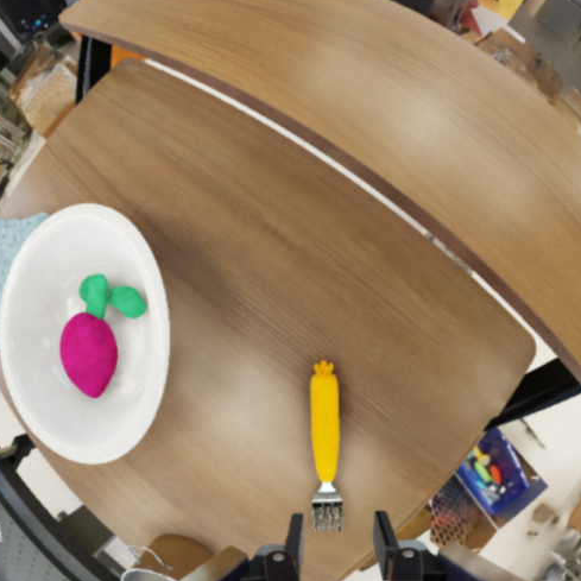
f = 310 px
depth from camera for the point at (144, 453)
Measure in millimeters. 249 millimeters.
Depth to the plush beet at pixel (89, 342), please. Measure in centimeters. 22.3 centimeters.
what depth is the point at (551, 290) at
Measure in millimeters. 117 millimeters.
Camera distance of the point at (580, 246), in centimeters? 11.8 centimeters.
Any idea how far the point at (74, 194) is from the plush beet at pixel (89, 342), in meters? 0.188 meters.
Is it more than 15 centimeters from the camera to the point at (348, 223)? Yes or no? Yes.
